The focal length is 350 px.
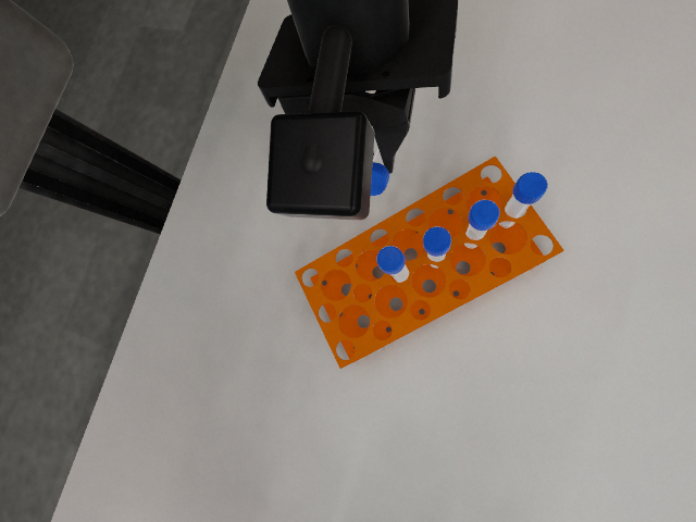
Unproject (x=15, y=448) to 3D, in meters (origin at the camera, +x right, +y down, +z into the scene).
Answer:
(-1.308, 0.739, 1.359)

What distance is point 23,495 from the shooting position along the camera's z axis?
1313mm

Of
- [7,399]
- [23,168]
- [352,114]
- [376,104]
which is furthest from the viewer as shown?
[7,399]

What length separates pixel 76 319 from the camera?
1400mm

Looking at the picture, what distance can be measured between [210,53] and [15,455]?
1801 mm

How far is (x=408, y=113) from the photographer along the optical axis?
18.9cm

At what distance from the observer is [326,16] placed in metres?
0.150

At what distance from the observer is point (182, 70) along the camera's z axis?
4.923ft

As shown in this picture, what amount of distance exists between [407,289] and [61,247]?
1.745 metres

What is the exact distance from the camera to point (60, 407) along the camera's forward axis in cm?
134.4

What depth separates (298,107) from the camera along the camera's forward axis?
0.628 ft

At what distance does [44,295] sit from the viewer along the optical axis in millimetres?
1462

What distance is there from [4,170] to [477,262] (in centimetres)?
41.3

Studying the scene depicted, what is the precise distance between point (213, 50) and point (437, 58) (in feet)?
5.440

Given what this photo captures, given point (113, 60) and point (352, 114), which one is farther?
point (113, 60)

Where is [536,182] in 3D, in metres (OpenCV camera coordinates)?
(0.137, -0.057, 0.251)

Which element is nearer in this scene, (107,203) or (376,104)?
(376,104)
